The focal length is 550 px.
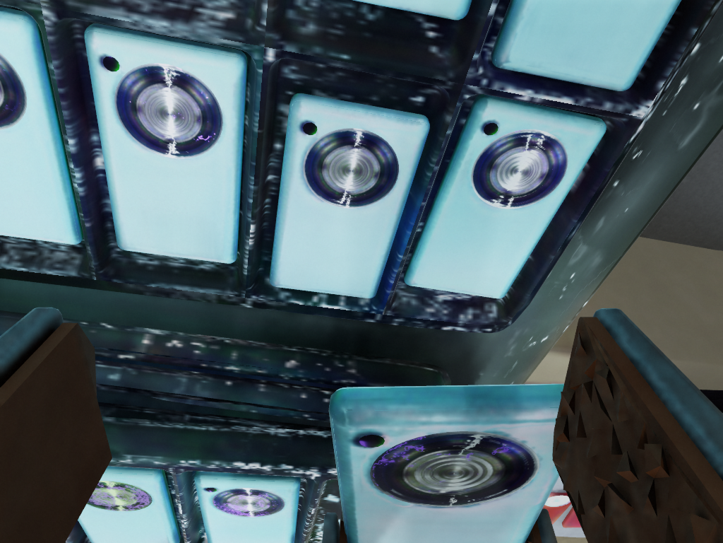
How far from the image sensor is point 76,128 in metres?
0.212

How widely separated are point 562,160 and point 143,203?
0.587 feet

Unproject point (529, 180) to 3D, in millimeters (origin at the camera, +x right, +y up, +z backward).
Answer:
(71, 39, -232)

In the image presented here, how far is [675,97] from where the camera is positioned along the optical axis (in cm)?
22.1

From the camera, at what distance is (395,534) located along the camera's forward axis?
15.9 centimetres

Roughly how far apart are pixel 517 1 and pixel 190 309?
0.225 m

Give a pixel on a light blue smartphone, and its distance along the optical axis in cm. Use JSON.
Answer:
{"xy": [140, 111], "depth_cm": 20.7}

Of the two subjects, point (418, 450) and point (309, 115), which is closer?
point (418, 450)

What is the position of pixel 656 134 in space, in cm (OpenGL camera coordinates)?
(12.6, 5.8, -23.3)

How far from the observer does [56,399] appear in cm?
6.9

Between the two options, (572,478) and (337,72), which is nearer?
(572,478)

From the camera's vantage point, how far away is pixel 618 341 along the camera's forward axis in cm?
6.8

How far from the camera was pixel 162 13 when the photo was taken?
182 millimetres

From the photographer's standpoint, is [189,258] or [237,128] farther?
[189,258]

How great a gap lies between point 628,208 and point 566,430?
8.48 inches

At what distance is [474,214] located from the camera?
0.245 m

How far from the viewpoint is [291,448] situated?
0.272 metres
